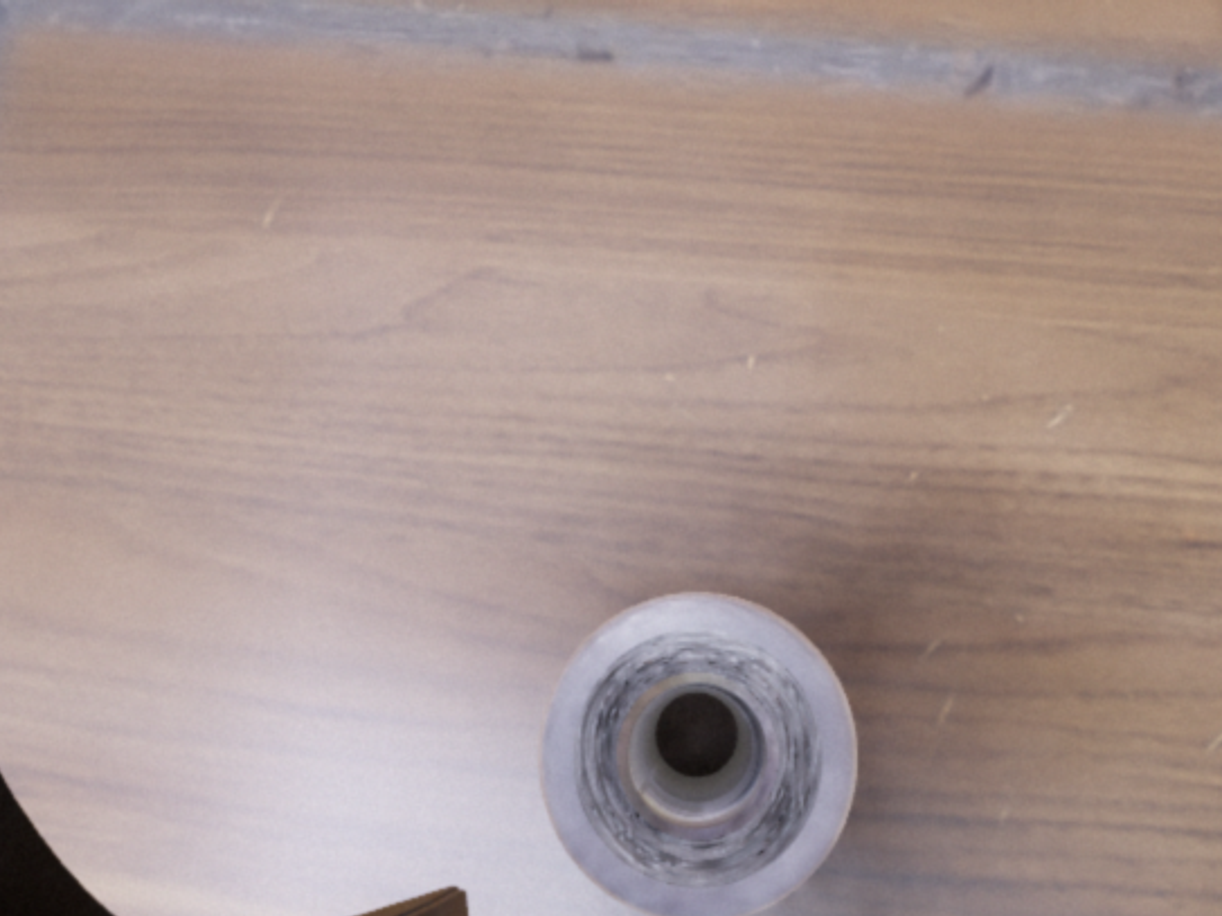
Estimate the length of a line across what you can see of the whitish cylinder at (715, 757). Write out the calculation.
True size: about 4.7 cm
Edges: (536, 757), (859, 757)
Size in pixels = 859 - 536 = 323 px
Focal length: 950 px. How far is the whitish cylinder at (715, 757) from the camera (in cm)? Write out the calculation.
Distance from the camera = focal length * true size / size in pixels = 950 * 4.7 / 323 = 13.8 cm
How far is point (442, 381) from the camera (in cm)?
25.9
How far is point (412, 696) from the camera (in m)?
0.24
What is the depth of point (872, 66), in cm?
27.9
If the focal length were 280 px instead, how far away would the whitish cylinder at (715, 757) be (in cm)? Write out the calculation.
Distance from the camera = focal length * true size / size in pixels = 280 * 4.7 / 323 = 4.1 cm
